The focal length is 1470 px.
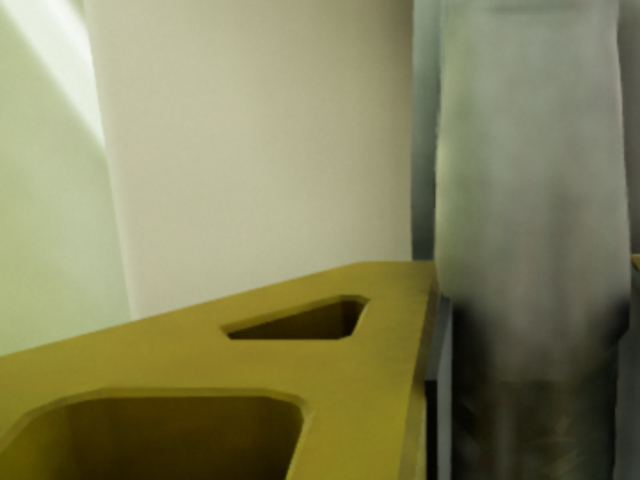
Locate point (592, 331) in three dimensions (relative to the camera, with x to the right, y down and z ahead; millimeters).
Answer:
(12, 4, 66)

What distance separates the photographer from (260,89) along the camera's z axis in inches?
3.84

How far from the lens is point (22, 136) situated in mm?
102

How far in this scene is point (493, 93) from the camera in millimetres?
65

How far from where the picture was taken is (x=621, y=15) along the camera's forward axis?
0.231 feet

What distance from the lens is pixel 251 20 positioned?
9.5cm

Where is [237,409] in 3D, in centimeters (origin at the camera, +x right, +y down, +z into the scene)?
(-0.3, 0.6, 5.7)

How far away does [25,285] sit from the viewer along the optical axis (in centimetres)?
10.9

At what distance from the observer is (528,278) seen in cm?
6.5

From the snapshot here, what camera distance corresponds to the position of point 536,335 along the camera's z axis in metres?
0.065

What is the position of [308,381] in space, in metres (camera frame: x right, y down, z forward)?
(0.000, 0.005, 0.057)

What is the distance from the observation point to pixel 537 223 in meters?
0.064
